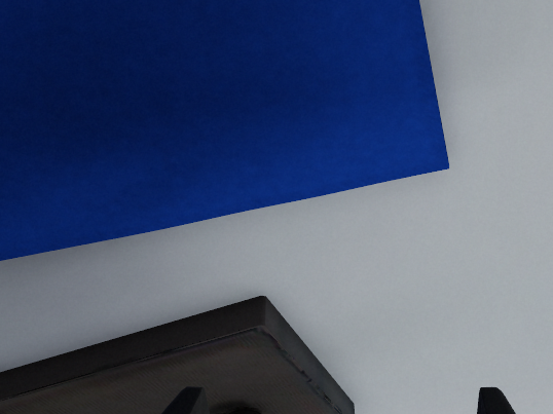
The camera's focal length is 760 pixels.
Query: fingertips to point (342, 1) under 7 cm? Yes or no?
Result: No.
